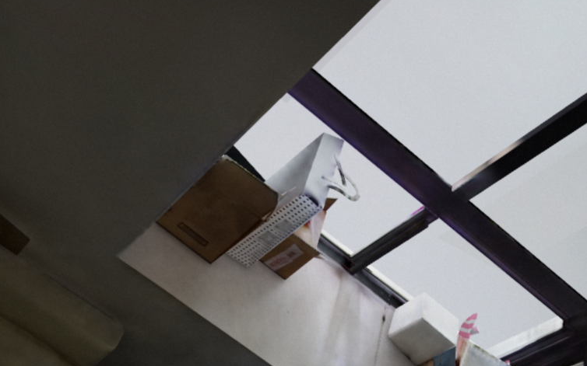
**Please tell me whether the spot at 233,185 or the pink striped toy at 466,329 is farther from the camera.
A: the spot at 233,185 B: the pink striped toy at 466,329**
B

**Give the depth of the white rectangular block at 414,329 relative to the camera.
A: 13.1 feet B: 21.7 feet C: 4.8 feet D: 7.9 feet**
D

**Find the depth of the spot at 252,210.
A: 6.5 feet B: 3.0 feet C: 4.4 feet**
A

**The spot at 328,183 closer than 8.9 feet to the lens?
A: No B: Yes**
B

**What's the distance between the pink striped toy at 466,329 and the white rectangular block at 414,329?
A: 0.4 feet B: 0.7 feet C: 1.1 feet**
B

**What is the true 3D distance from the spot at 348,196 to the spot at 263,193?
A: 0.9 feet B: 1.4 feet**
A

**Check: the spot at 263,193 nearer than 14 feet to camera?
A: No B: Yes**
B

